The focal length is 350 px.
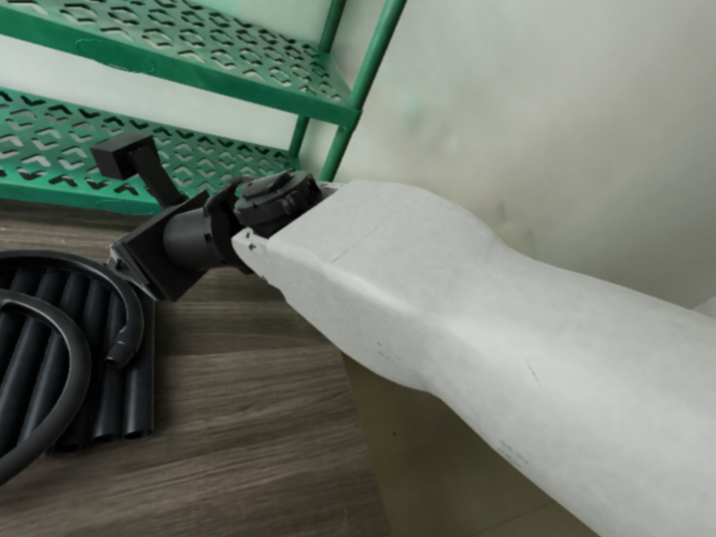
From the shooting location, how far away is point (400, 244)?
0.616ft

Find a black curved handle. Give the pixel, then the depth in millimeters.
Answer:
(134, 313), 385 millimeters

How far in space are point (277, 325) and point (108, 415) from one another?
21.3 centimetres

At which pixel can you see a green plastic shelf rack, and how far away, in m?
(227, 80), 0.379 m

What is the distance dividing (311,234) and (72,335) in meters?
0.299

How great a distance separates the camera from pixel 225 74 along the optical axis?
0.374 meters

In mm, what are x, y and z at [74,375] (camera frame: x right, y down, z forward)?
(-261, 99, 326)

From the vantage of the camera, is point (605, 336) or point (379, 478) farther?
point (379, 478)

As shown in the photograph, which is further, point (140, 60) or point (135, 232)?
point (140, 60)

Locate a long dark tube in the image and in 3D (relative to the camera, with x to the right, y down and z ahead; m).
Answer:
(110, 411), at (-0.235, 0.136, 0.336)

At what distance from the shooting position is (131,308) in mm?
387

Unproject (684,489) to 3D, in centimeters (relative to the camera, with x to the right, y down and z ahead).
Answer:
(10.4, 7.0, 11.0)

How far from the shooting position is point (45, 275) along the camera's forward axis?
0.398 meters

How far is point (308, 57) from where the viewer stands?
1.673 feet

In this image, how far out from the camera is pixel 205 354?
0.432 meters

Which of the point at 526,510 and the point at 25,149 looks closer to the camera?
the point at 25,149

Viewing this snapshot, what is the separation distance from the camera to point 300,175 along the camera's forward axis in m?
0.271

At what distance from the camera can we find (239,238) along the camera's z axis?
0.837 feet

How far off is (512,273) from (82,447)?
401 millimetres

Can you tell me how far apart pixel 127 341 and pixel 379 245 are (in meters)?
0.315
